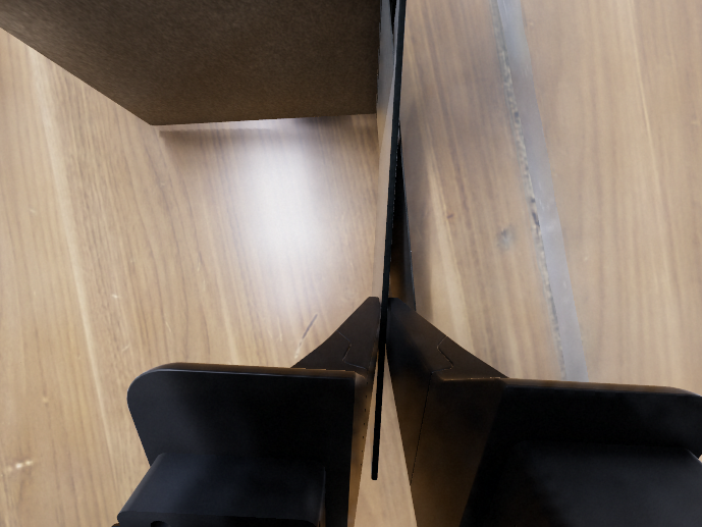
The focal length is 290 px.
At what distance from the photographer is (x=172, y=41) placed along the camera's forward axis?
14.4 centimetres

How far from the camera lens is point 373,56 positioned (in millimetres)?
155

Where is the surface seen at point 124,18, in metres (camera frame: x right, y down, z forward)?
(-0.097, -0.105, 0.132)

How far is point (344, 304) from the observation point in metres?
0.221

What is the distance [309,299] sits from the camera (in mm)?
222

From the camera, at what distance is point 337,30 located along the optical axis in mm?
138

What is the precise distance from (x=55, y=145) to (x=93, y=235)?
74 millimetres

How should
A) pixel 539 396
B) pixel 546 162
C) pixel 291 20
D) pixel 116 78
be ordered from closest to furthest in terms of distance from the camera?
pixel 539 396 → pixel 291 20 → pixel 116 78 → pixel 546 162

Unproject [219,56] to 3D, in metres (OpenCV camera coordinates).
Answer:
(-0.067, -0.105, 0.154)

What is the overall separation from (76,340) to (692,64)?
521mm

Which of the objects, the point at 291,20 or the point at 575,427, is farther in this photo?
the point at 291,20

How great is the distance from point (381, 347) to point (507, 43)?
0.259 m

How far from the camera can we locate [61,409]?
0.226 m

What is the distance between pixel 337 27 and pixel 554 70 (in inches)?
7.40

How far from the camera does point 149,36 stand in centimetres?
14.1

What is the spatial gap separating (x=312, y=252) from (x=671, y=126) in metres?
0.296

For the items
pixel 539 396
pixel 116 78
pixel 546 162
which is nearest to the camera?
pixel 539 396

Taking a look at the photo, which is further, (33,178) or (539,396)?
(33,178)

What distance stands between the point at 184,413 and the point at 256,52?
17.2cm

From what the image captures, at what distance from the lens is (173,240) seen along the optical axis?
8.89 inches

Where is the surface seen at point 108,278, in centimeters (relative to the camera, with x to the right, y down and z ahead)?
(-18.5, 1.3, 22.6)

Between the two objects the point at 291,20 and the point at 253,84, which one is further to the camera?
the point at 253,84

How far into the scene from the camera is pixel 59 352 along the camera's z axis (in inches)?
8.91
